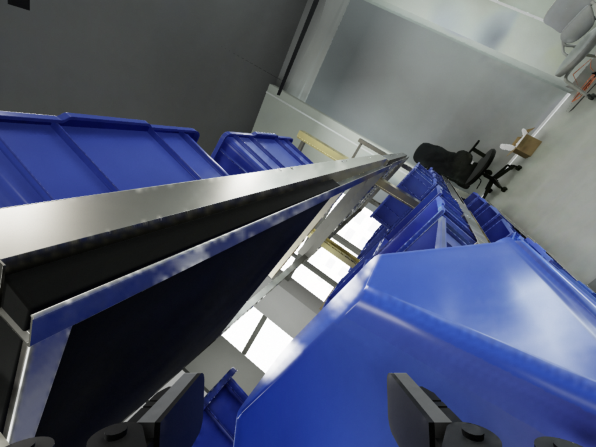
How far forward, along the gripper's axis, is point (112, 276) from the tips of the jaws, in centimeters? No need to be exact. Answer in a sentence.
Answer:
The fingertips would draw level with point (112, 276) after a forward move of 14 centimeters.
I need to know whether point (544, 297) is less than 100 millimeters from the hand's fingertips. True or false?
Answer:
false
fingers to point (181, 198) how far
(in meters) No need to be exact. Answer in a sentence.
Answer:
The separation between the fingertips and point (181, 198) measures 0.32 meters.
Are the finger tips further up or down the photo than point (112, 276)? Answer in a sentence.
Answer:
The finger tips are further down in the photo.
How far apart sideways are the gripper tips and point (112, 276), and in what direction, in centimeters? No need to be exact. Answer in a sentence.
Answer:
Compared with the fingertips, point (112, 276) sits off to the side by 17 centimeters to the left.
